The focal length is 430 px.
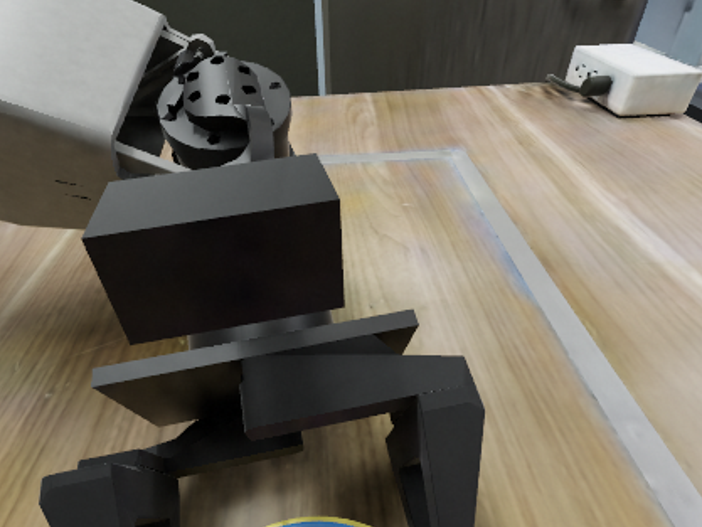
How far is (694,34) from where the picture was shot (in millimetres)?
1405

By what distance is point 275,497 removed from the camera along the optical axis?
0.590 ft

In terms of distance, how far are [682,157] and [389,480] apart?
0.427m

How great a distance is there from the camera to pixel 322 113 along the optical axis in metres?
0.563

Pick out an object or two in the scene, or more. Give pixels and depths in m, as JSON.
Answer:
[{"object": "white adapter box", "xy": [657, 93], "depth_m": 0.501}]

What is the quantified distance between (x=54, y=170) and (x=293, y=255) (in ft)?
0.496

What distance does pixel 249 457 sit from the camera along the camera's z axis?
0.160 metres

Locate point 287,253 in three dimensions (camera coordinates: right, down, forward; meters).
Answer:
(-0.012, -0.002, 0.076)

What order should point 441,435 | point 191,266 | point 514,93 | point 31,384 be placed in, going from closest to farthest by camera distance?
point 191,266, point 441,435, point 31,384, point 514,93

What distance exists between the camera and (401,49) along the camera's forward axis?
59.87 inches

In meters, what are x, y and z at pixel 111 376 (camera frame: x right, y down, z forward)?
(-0.073, 0.034, 0.123)

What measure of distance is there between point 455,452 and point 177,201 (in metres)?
0.103

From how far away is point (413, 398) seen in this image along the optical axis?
132mm

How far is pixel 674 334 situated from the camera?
258mm

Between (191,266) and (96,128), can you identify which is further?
(96,128)

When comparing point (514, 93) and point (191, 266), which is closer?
point (191, 266)

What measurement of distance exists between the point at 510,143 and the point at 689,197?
0.159m

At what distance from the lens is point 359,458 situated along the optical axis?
195mm
